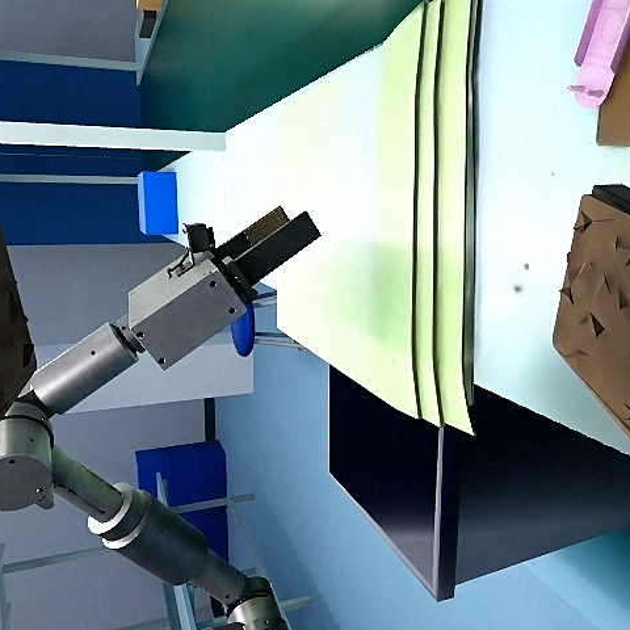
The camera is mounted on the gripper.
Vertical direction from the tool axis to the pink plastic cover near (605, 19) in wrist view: up
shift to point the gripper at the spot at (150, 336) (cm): left: 11, down: 19
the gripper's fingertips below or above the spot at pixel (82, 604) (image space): above
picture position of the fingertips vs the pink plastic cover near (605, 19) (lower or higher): lower
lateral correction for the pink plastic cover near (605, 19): right
